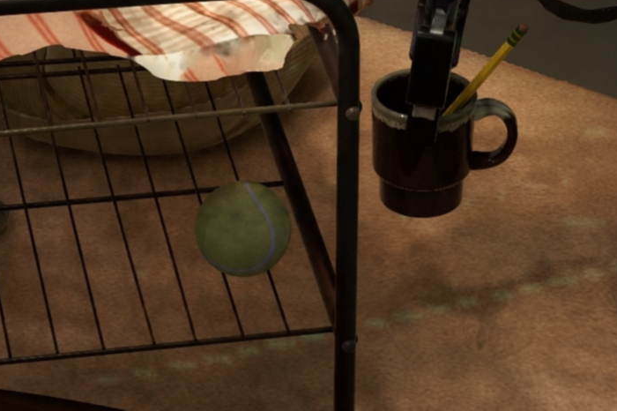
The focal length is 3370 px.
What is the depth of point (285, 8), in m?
2.166
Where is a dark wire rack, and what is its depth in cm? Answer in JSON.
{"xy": [344, 90], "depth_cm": 209.6}
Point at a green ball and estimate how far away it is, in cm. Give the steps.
Location: (253, 242)
Endpoints: (195, 228), (291, 228)
Size in pixels = 291 − 195 = 96 px
Actual size ≈ 6.4 cm
Distance from the camera = focal length × actual size ÷ size in pixels = 3370 × 6.4 ÷ 96 = 224.7 cm
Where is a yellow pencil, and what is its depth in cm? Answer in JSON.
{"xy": [474, 85], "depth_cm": 237.6}
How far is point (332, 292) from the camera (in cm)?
223.3
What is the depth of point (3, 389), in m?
2.378
